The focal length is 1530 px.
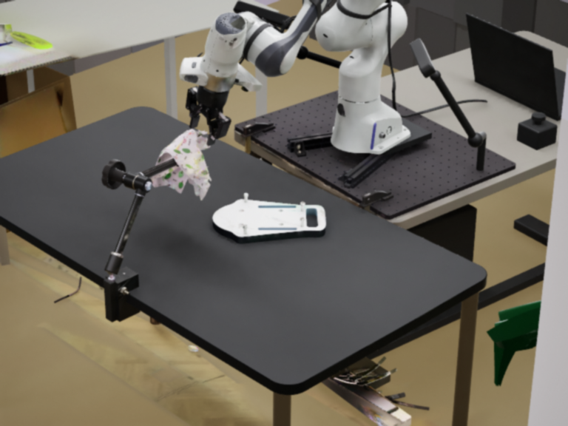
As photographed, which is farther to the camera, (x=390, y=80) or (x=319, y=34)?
(x=390, y=80)

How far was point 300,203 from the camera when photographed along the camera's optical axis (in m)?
3.830

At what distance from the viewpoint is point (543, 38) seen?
16.085ft

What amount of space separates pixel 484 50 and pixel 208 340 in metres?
1.539

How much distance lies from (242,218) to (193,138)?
0.264m

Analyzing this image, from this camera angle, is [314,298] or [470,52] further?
[470,52]

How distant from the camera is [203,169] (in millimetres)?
3689

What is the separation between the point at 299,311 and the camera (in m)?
3.476

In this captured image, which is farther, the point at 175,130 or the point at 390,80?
the point at 390,80

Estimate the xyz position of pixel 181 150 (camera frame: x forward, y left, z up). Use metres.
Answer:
(3.663, 0.246, 0.150)

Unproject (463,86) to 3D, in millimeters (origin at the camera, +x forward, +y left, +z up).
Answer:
(4574, -537, 378)

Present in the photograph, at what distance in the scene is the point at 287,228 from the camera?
3.770 m

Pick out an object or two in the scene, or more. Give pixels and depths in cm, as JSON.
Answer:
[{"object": "black rectangular panel", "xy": [505, 49], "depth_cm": 439.4}, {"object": "white patterned cloth", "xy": [180, 147], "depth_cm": 366.5}]

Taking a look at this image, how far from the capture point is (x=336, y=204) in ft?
12.845

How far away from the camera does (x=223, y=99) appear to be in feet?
11.828

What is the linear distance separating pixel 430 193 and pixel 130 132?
878mm

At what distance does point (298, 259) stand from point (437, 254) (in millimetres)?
338

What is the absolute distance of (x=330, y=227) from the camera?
381.2cm
